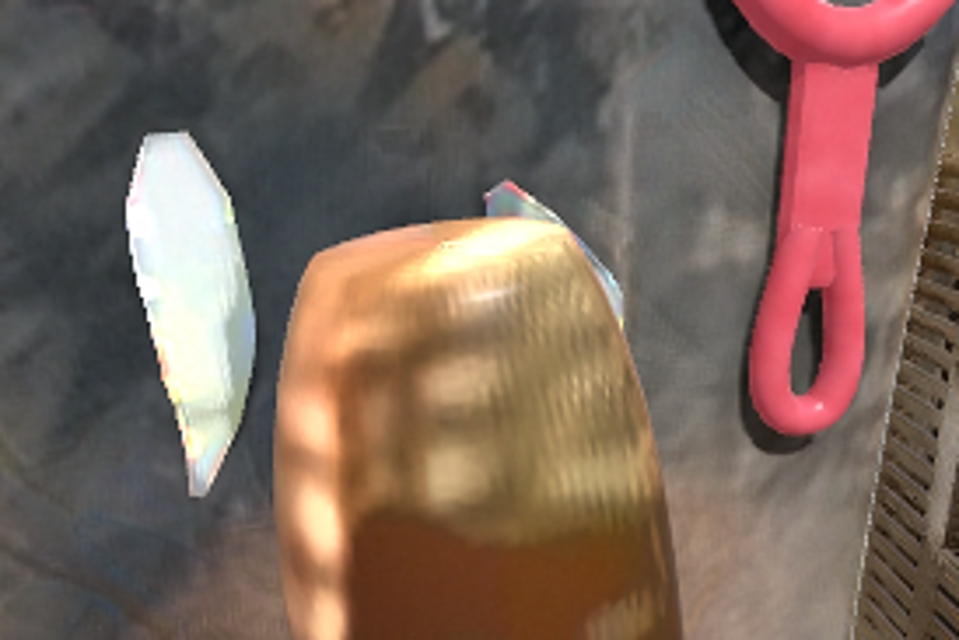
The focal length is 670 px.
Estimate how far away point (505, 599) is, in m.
0.10
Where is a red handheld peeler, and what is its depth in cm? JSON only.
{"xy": [820, 141], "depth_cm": 14.7}
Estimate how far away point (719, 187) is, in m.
0.15
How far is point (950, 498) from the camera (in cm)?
28.4
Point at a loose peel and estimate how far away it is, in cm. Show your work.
Pixel: (173, 169)
Endpoints: (160, 133), (229, 443)
Size in pixels = √((229 − 160)² + (443 − 133)²) = 318 px
Real size ≈ 6.5 cm
Depth = focal length × real size / size in pixels = 670 × 6.5 / 318 = 13.7 cm
